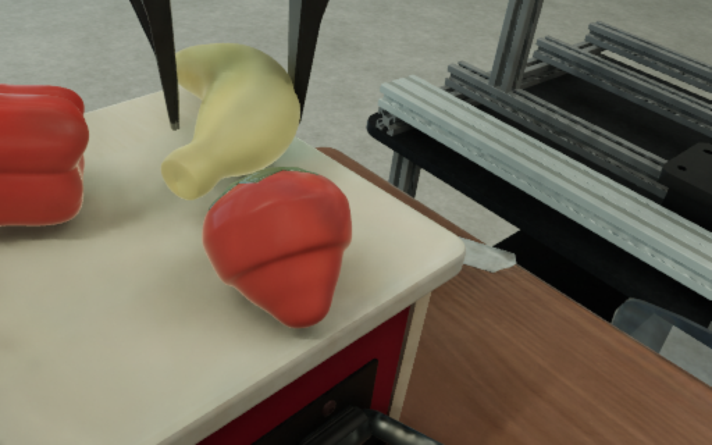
Range to the yellow banana at (x=238, y=139) (cm)? Number only. 22.4
what is distance of the red strawberry at (x=274, y=237) to the camera
Use cm. Number only. 18.2
Could you figure out which of pixel (x=43, y=327) and pixel (x=121, y=67) is farther away? pixel (x=121, y=67)
Tell me the distance from the viewpoint to pixel (x=20, y=63). Use cm. Number only. 198.8
how far away is pixel (x=141, y=230) from the camera in this shot
Use cm. Number only. 22.8
What's the distance from my viewpoint to pixel (x=294, y=383) (cm)? Number only. 21.3
am i right that pixel (x=305, y=21) is further from camera than pixel (x=490, y=302) Nope.
